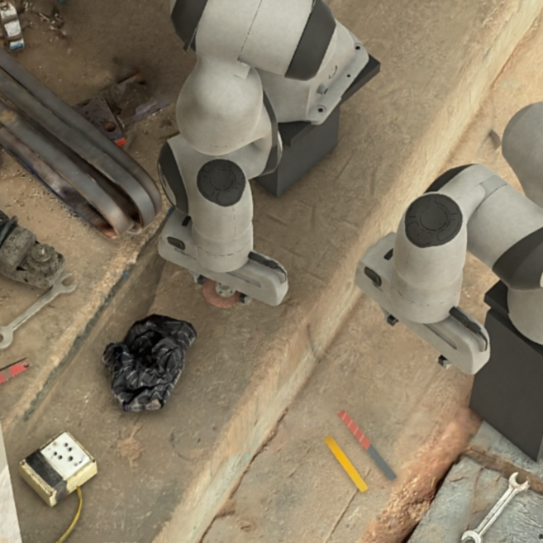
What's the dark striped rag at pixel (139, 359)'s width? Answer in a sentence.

To grasp the dark striped rag at pixel (139, 359), the gripper must open about 0.12 m.

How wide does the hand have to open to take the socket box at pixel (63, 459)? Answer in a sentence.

The span of the socket box at pixel (63, 459) from edge to edge is 0.09 m.

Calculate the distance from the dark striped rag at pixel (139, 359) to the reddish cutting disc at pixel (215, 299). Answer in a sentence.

The estimated distance from the reddish cutting disc at pixel (215, 299) to the dark striped rag at pixel (139, 359) is 0.15 m.

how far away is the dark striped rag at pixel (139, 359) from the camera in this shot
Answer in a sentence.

The dark striped rag at pixel (139, 359) has a depth from the camera of 3.45 m.

